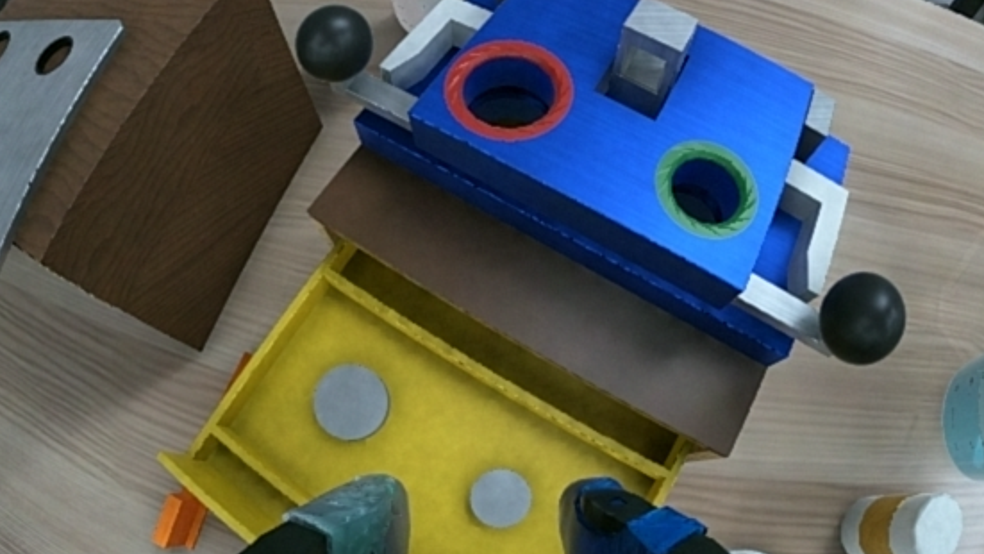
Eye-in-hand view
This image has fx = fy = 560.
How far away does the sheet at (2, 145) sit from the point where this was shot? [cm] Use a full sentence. Measured from the camera, the sheet at (2, 145) is 15.9 centimeters away.
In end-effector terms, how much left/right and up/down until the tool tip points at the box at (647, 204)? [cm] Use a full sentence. The sideways and vertical offset from the gripper's axis to the box at (647, 204) is 3.7 centimeters to the right and 4.4 centimeters up.
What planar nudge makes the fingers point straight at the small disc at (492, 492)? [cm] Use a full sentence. In the wrist camera view, aligning the jaws with the small disc at (492, 492) takes a move of 0.2 centimeters to the right and 4.2 centimeters down.
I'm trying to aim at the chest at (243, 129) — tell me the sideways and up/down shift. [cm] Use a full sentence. Lining the jaws up with the chest at (243, 129) requires a translation of 11.2 centimeters to the left and 5.4 centimeters up.
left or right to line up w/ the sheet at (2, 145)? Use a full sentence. Horizontally, the sheet at (2, 145) is offset from the gripper to the left.
